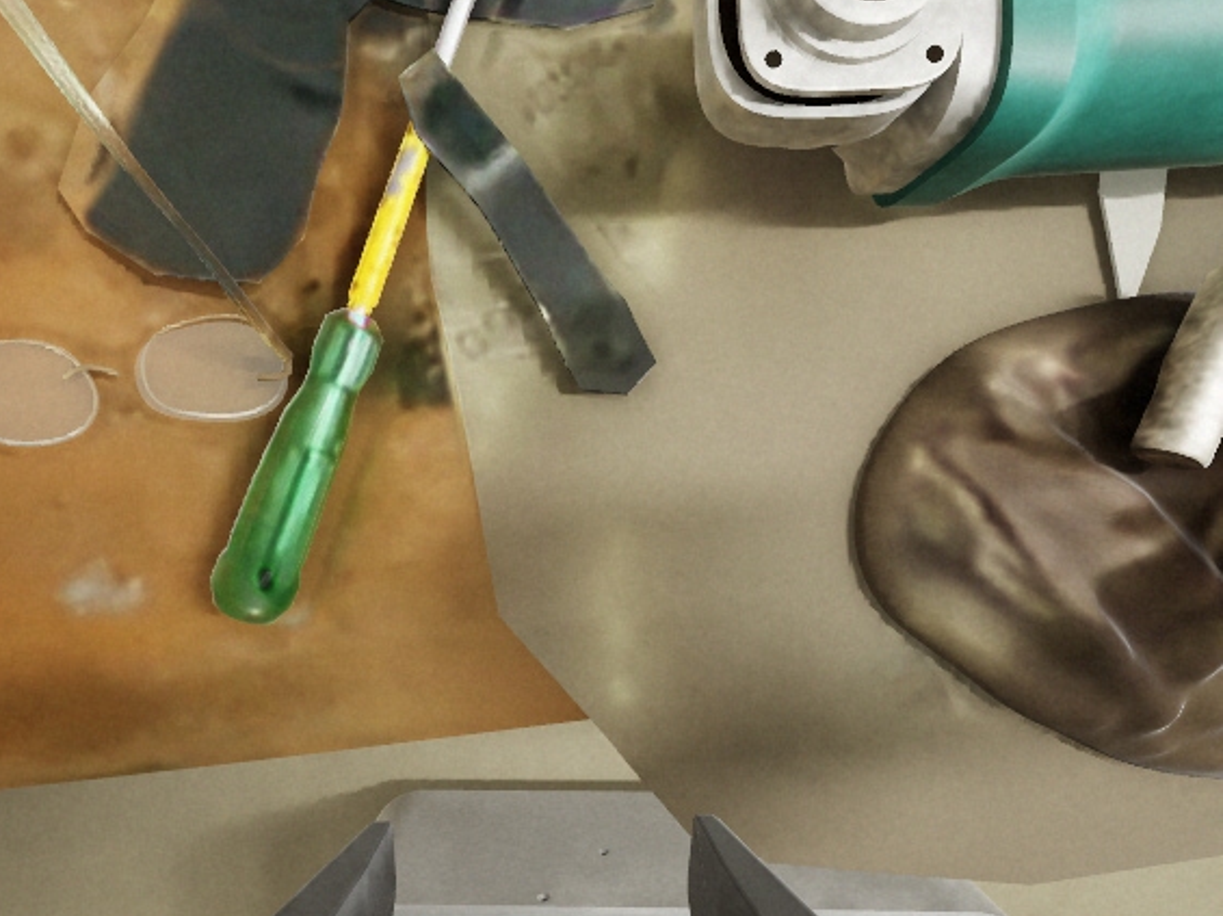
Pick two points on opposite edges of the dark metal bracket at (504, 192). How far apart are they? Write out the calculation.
Real size: about 13.0 cm
Endpoints: (418, 58), (631, 389)
Size in pixels = sqrt((631 - 418)^2 + (389 - 58)^2) = 394 px
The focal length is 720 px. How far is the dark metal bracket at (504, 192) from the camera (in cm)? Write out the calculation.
Distance = focal length * real size / size in pixels = 720 * 13.0 / 394 = 23.8 cm
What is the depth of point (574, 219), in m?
0.26
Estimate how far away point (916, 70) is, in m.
0.18
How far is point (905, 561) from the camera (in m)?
0.25
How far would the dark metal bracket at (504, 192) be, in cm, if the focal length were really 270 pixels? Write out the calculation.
Distance = focal length * real size / size in pixels = 270 * 13.0 / 394 = 8.9 cm
